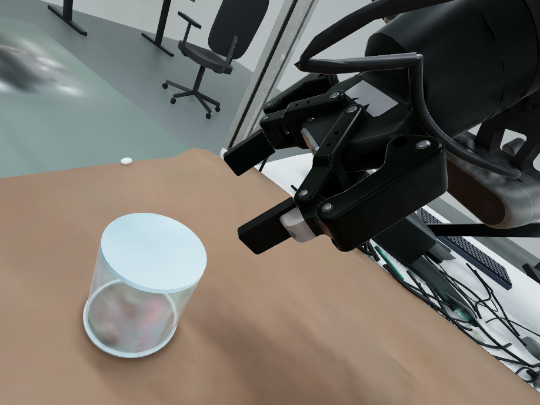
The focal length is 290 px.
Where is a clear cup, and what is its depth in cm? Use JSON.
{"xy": [122, 304], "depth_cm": 20.8}
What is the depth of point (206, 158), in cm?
59.8
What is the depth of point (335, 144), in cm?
15.0
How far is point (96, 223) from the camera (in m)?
0.35
